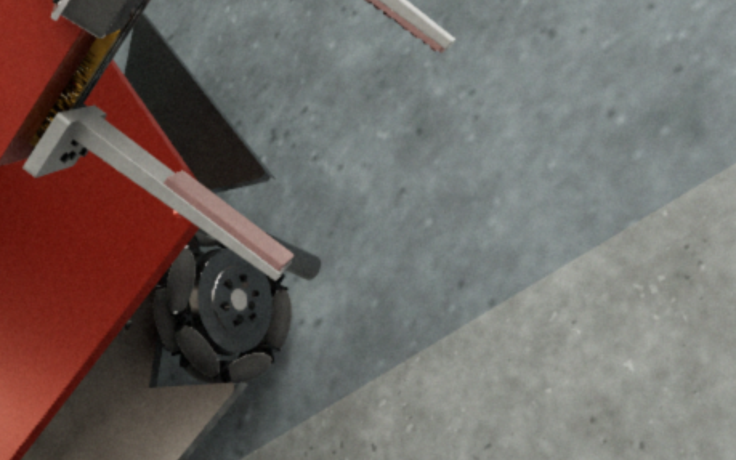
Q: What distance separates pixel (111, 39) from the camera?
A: about 41.2 centimetres
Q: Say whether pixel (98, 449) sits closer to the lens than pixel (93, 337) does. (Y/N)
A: N
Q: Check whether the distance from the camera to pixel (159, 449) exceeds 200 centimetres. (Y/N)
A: N
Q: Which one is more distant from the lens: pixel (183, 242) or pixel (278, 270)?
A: pixel (183, 242)
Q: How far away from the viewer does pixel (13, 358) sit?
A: about 83.3 centimetres
